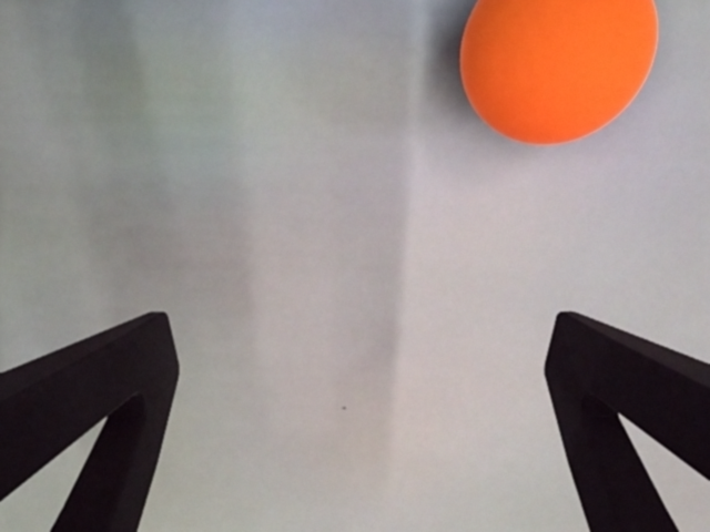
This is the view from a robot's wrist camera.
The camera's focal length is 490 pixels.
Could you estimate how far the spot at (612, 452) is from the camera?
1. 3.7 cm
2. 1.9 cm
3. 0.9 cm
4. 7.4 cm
4
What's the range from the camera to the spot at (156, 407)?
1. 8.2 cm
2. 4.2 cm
1
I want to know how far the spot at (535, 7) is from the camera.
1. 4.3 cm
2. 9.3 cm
2
